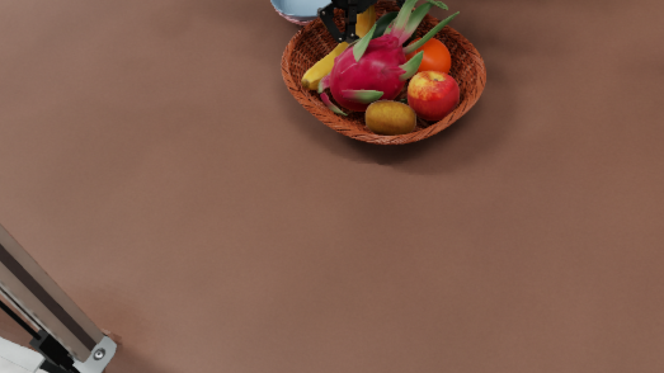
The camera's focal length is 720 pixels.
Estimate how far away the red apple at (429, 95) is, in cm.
99.7
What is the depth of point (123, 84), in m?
1.294
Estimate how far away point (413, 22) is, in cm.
104.7
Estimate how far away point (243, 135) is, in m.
1.129
